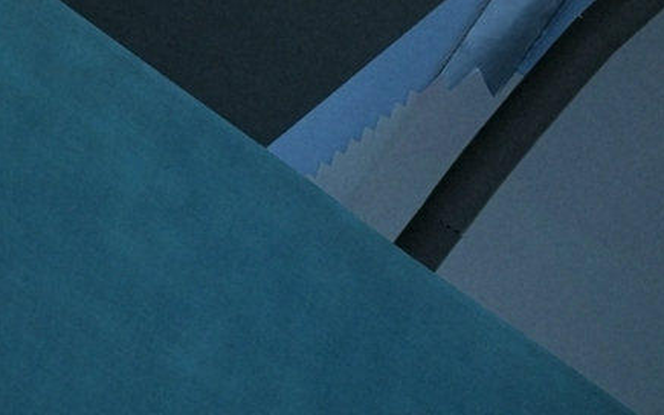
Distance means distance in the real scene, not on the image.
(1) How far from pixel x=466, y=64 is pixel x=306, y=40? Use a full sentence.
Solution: The distance separating pixel x=306, y=40 and pixel x=466, y=64 is roughly 0.119 m.
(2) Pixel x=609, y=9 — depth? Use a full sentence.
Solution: Looking through the camera, pixel x=609, y=9 is about 1.125 m away.
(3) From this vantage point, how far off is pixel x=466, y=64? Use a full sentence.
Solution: From where the picture was taken, pixel x=466, y=64 is about 1.215 m away.
